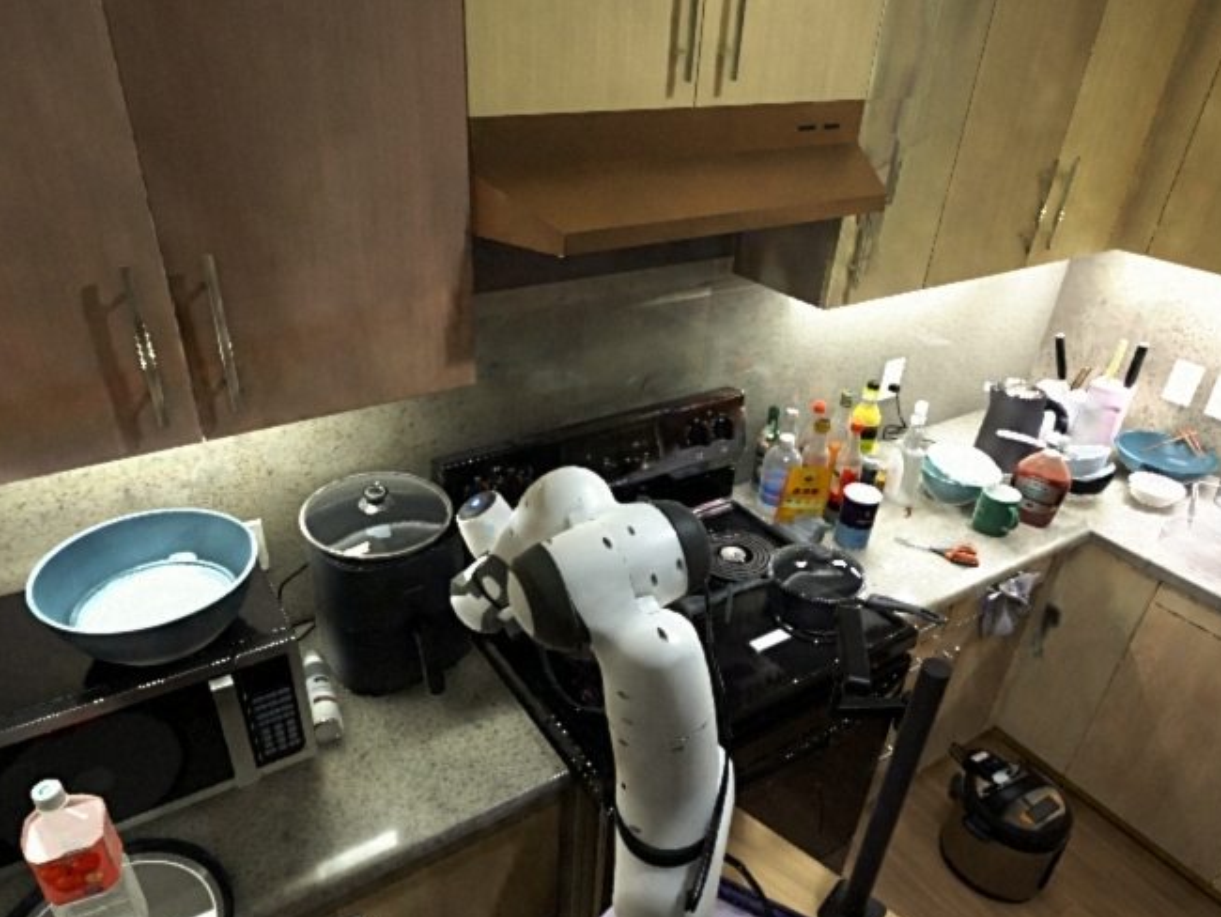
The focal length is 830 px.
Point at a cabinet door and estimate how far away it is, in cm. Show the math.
Position in the image: (352, 15)
Endpoints: (127, 114), (463, 43)
Size in pixels = √((463 - 127)² + (114 - 43)²) = 343 px
Physical size ≈ 40.7 cm
Distance = focal length · physical size / size in pixels = 830 · 40.7 / 343 = 98.5 cm
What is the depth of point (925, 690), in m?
0.999
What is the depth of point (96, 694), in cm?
113.9
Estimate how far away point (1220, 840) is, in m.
2.057
